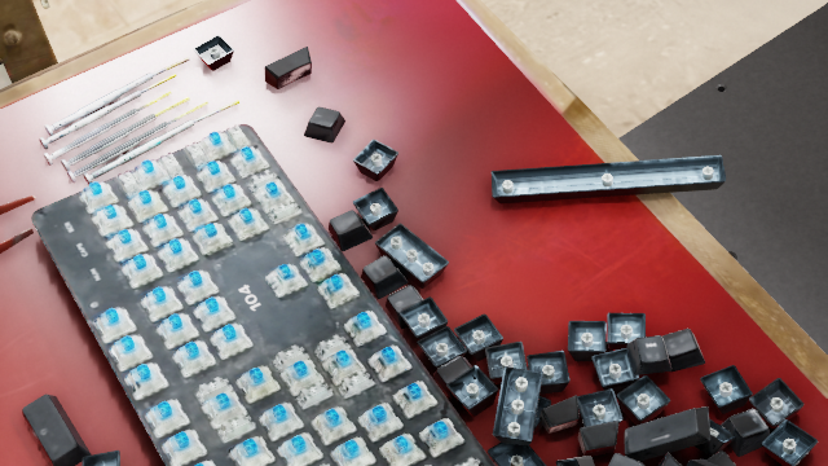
nearer item, the keycap at (x=784, y=449) vs the precision screwdriver at (x=120, y=91):
The keycap.
the upturned spacebar keycap at (x=616, y=184) span:
12.0 cm.
the keyboard at (x=289, y=330) observed depth:
73.6 cm.
